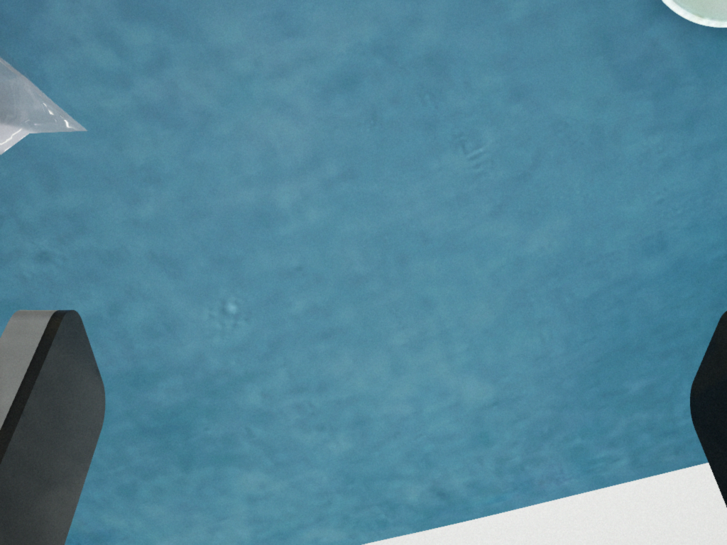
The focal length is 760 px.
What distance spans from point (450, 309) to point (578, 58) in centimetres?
14.6

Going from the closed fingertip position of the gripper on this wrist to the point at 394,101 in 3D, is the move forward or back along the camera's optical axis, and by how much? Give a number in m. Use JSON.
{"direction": "forward", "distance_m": 0.214}

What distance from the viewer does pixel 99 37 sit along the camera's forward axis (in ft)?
0.99

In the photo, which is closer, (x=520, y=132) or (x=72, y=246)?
(x=520, y=132)

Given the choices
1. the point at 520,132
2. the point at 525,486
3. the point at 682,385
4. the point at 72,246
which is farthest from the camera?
the point at 525,486

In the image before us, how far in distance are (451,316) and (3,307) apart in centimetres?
23.3

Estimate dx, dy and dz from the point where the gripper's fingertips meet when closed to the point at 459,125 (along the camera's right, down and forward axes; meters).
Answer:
(0.037, -0.072, 0.222)

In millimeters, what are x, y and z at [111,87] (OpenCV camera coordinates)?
(-105, -77, 317)

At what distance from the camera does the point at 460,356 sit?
42.5 cm

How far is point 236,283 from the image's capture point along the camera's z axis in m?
0.39

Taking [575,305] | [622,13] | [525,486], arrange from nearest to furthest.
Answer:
[622,13]
[575,305]
[525,486]

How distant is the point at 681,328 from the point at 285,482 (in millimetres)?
262

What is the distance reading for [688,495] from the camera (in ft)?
5.85

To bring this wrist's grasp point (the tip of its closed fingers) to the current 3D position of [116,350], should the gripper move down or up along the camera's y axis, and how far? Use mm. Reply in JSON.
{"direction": "down", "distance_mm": 35}

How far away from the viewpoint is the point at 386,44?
30.7cm

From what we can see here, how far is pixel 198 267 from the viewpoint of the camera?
1.246ft

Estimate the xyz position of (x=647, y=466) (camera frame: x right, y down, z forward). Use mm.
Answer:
(185, 127, 496)

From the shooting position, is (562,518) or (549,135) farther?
(562,518)

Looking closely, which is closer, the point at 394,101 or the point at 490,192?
the point at 394,101

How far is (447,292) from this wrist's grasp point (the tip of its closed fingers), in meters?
0.29

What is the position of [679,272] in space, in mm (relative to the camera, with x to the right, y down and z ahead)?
(162, 0, 389)

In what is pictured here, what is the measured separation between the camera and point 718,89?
1.062 feet

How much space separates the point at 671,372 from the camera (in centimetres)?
43.8

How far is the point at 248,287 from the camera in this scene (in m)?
0.39

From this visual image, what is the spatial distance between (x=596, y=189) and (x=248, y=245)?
0.550ft

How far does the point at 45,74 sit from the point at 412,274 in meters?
0.19

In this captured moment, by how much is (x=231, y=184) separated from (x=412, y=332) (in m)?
0.13
